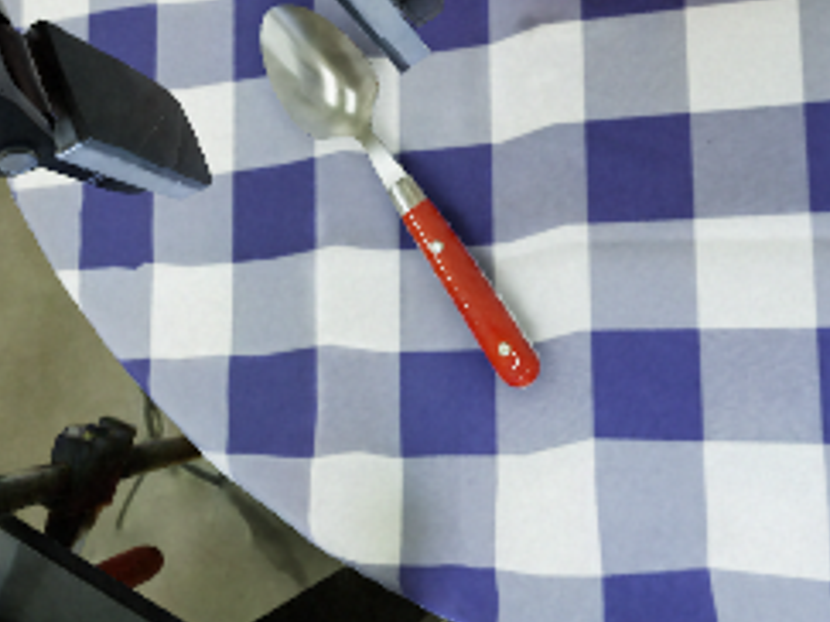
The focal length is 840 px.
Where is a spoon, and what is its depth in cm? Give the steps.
Location: (309, 80)
Opposite edges: (269, 14), (529, 338)
Size in pixels = sqrt((529 - 269)**2 + (338 - 14)**2) = 415 px
Actual size ~ 17.9 cm
Depth = focal length * actual size / size in pixels = 840 * 17.9 / 415 = 36.2 cm
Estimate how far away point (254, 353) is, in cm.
37.6
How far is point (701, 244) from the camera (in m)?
0.324
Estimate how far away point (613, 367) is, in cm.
32.9
